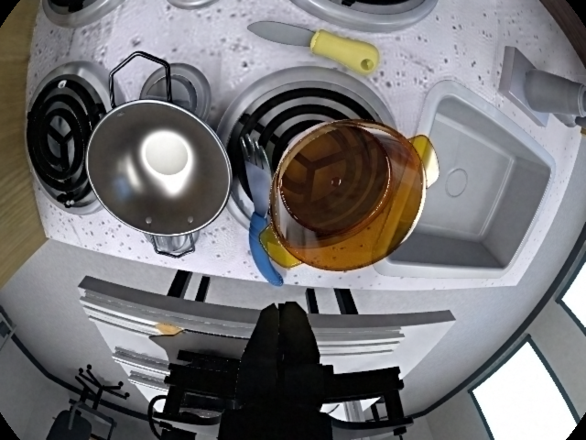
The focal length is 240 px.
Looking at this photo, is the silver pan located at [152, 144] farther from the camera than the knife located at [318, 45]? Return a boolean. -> True
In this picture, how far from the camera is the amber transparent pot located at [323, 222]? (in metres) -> About 0.165 metres
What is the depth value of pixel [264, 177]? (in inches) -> About 5.2 inches
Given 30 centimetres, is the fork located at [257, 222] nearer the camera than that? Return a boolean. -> True
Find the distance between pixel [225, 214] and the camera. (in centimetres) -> About 18.0 centimetres
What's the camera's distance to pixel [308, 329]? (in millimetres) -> About 98 millimetres
